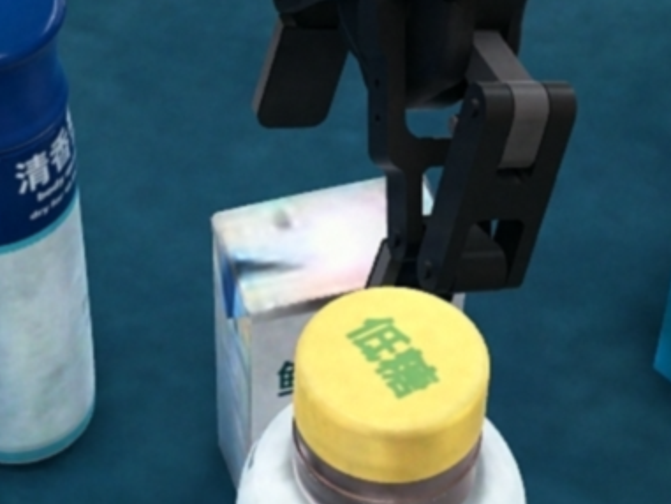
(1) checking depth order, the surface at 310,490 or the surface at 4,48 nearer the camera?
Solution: the surface at 310,490
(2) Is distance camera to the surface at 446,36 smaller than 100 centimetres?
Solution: yes
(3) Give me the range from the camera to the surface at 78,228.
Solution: 65.0 centimetres
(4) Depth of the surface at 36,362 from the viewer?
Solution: 66.6 centimetres
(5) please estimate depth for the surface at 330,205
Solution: 63.8 centimetres
